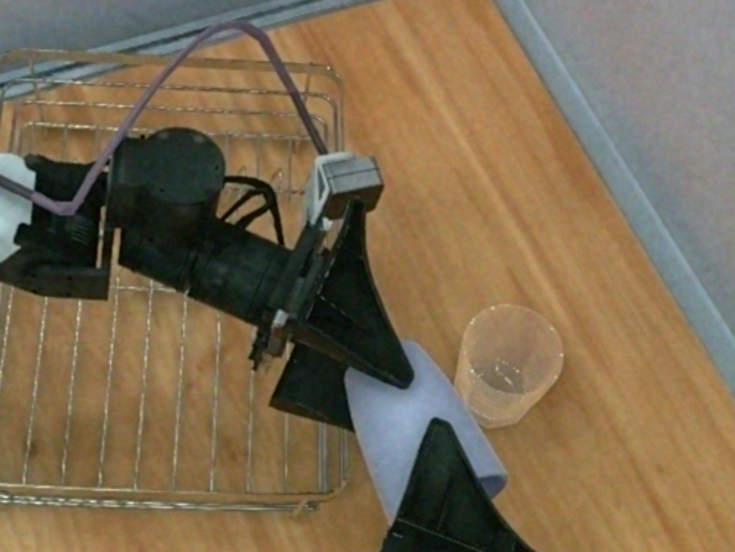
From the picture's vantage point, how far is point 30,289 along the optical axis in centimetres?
86.1

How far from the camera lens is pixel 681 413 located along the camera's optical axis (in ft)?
3.930

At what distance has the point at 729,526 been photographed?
1153 mm

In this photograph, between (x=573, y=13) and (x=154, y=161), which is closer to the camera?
(x=154, y=161)

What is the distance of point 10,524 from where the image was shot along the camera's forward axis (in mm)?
1076

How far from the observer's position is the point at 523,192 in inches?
50.78

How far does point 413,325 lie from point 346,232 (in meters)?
0.366

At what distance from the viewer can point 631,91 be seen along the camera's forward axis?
50.55 inches

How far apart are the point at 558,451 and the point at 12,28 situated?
65.6 cm

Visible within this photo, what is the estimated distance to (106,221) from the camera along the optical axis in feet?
2.730

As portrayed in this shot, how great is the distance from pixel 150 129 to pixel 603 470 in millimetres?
512

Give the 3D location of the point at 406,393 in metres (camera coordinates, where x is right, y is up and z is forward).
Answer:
(0.024, -0.072, 0.828)

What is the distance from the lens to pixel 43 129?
1.240m

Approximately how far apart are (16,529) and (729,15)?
71.7 cm

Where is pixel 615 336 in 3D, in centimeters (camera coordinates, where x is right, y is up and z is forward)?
(22.5, -5.4, 122.7)

